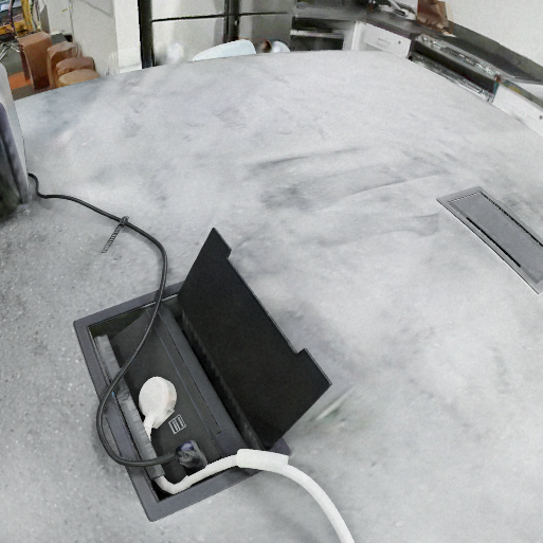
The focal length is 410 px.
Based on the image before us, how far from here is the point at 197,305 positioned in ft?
1.370

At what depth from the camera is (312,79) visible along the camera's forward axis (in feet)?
3.236

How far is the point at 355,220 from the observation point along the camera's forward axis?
0.570 metres

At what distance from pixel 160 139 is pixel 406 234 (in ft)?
1.471

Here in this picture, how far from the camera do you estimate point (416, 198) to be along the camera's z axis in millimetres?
633

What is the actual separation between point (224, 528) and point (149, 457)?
0.092 metres

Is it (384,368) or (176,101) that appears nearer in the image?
(384,368)

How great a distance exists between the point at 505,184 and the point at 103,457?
81.2cm

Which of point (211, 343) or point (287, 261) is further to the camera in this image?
point (287, 261)

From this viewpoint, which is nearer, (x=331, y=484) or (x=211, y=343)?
(x=331, y=484)

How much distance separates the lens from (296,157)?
0.680 meters

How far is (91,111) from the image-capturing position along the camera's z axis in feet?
2.540

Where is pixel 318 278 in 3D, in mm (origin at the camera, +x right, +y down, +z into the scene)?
(55, 9, 483)

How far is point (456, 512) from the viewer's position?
0.299 m

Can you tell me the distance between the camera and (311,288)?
18.55 inches

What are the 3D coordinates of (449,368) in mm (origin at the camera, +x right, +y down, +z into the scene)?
(194, 102, 410)

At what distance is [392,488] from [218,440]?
16.1 cm
